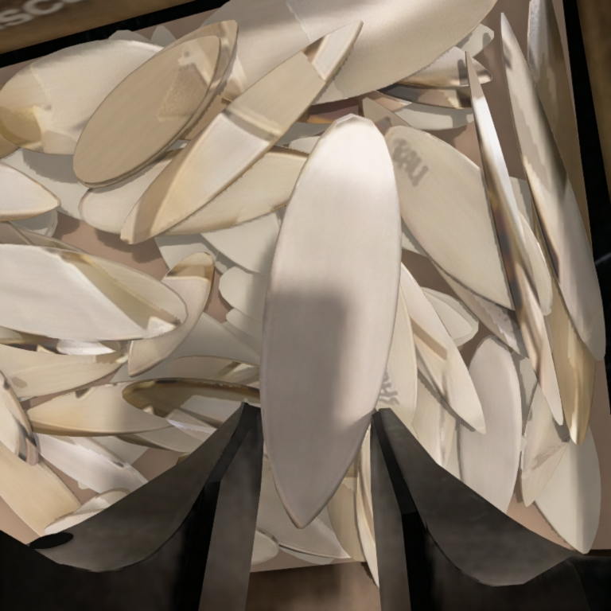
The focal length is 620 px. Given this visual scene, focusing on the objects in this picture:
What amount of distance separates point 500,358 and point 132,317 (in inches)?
5.49

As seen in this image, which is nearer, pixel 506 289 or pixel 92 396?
pixel 506 289

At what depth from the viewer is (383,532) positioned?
0.390 feet

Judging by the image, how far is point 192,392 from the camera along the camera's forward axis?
239mm

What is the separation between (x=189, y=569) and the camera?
0.087 metres

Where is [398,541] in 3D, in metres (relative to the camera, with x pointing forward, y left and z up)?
(0.092, -0.014, -0.035)

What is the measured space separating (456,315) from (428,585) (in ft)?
0.500

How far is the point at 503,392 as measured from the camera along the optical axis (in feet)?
0.774

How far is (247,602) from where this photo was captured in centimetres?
28.1

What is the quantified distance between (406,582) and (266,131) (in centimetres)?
15.7

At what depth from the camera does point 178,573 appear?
0.081 m

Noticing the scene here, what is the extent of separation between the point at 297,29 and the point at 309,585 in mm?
231

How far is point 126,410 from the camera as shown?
0.879 feet

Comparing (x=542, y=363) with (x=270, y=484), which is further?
(x=270, y=484)

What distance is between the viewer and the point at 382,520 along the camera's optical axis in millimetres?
120

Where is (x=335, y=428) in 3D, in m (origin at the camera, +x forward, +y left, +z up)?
(0.149, -0.007, -0.030)

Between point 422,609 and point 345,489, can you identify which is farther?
point 345,489
